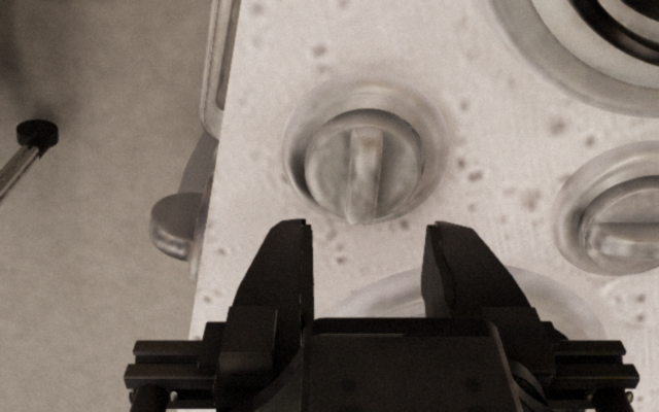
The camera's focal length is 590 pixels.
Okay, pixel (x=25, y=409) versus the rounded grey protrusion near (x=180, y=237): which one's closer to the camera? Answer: The rounded grey protrusion near (x=180, y=237).
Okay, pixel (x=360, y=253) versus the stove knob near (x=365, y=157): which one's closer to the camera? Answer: The stove knob near (x=365, y=157).
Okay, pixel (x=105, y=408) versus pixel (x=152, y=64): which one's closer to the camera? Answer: Pixel (x=152, y=64).
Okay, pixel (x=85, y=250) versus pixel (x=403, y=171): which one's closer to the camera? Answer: Pixel (x=403, y=171).
